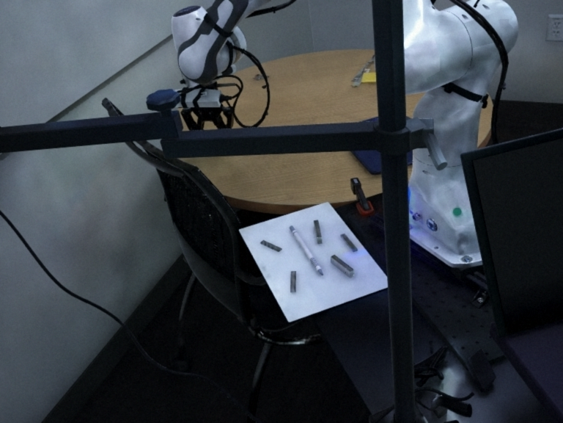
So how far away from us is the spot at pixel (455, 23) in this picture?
approximately 0.95m
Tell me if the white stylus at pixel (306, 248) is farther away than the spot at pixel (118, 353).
no
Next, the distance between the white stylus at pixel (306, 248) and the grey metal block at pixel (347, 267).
approximately 0.11m
